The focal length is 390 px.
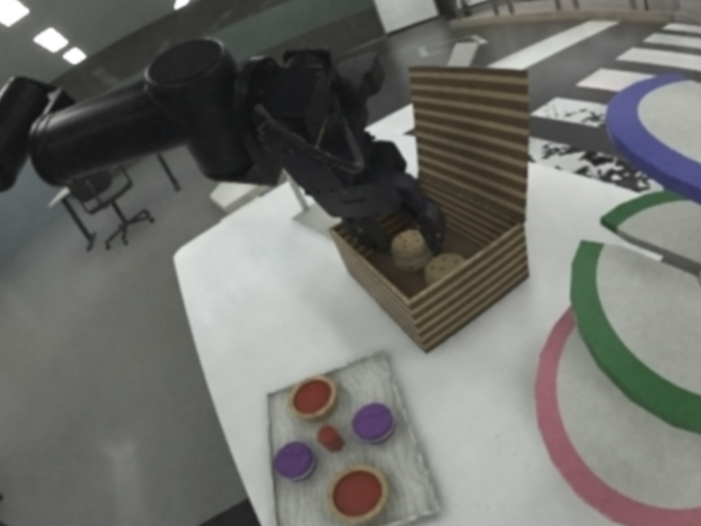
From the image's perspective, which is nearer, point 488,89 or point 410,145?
point 488,89

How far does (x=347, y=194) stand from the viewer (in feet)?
1.181

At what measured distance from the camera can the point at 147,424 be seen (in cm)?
146.3

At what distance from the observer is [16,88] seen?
28.9cm

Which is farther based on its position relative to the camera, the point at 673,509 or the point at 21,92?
the point at 21,92

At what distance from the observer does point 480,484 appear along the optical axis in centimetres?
26.5

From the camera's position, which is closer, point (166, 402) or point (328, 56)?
point (328, 56)

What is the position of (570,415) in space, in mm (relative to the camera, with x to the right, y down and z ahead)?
(145, 101, 217)

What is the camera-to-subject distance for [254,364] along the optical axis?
0.465 m

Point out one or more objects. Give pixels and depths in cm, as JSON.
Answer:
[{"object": "tart", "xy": [361, 484], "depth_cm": 28.5}, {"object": "macaron", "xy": [376, 431], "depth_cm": 31.4}]

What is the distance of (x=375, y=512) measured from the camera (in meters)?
0.258

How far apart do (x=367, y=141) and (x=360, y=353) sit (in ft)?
0.736

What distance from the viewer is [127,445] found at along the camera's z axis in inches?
54.76

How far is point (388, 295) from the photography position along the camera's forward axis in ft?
1.307

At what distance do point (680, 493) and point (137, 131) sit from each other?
0.470m

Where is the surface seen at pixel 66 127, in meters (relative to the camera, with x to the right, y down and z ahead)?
(-0.268, -0.124, 0.285)

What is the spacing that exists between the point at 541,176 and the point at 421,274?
0.270m

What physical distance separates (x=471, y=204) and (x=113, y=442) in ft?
5.898
